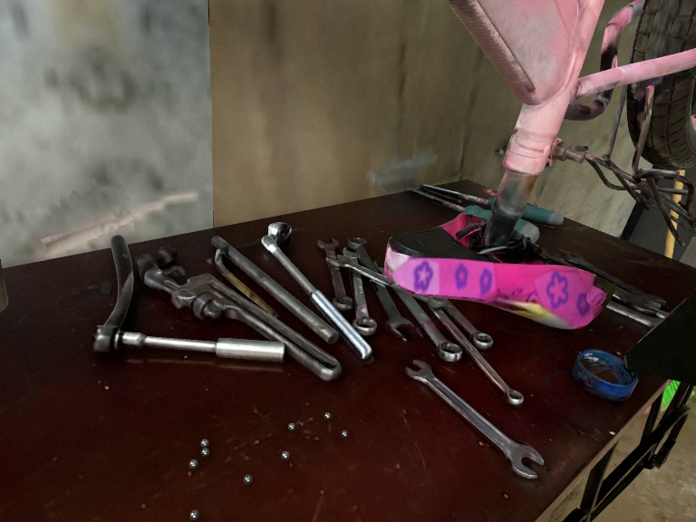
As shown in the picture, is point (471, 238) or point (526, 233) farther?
point (526, 233)

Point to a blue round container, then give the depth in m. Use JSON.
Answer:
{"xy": [604, 365], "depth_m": 0.374}

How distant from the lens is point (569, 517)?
1.295 ft

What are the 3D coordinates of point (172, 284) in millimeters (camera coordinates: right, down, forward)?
(-151, 20, 402)

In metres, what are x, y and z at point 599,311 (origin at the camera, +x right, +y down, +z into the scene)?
(0.209, 0.042, 0.387)

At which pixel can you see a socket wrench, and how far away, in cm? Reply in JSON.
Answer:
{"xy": [246, 348], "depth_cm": 33.2}

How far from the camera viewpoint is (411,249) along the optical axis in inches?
12.26

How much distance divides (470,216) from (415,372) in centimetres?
18.8

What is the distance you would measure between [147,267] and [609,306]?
0.447m

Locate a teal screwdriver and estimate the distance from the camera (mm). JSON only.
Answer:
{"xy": [533, 213], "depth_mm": 662}

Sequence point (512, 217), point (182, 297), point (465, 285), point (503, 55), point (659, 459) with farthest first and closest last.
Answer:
point (659, 459) > point (182, 297) > point (512, 217) > point (465, 285) > point (503, 55)

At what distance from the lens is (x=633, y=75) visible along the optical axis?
0.327 meters

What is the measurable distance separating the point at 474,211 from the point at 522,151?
11.69 inches

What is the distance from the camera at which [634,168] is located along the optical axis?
1.306ft

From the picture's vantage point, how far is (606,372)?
0.371 meters

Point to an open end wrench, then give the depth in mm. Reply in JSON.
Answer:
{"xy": [514, 459], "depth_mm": 283}

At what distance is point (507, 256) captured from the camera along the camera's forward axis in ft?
1.200

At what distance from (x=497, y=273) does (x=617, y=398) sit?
5.19 inches

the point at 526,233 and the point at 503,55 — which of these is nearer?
the point at 503,55

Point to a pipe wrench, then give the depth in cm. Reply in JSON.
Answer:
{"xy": [197, 293], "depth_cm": 39.1}

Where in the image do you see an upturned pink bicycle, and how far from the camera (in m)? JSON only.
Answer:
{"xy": [541, 33], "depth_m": 0.279}

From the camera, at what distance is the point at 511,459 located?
0.284 meters

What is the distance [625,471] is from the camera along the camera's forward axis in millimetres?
452
